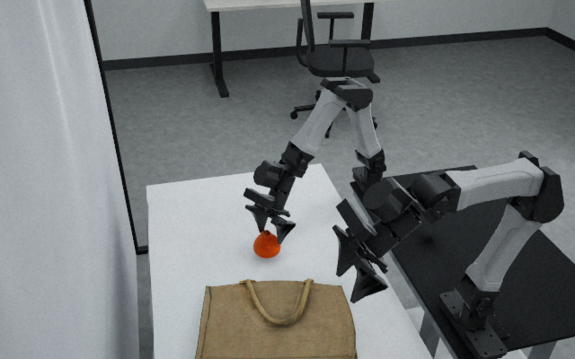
Determine the distance from the surface at (150, 167) to the surface at (207, 175). Round it.
Answer: 0.4m.
Can you tell how far the surface at (434, 214) is from the camera? Round it.
Answer: 1.0m.
As seen in the photo, which lies farther from the camera: the surface at (150, 167) or the surface at (402, 270)?
Answer: The surface at (150, 167).
How far away does the surface at (237, 358) sit from the point where this was shot? Round it.
Answer: 1.2m.
What is the direct line distance between the surface at (402, 270) and the orange fruit at (266, 248)? Round it.
Answer: 0.4m.
Quick one: depth of the surface at (207, 175)? Round it.
Answer: 3.3m.
depth of the orange fruit at (266, 248)
Round it.
Answer: 1.6m.
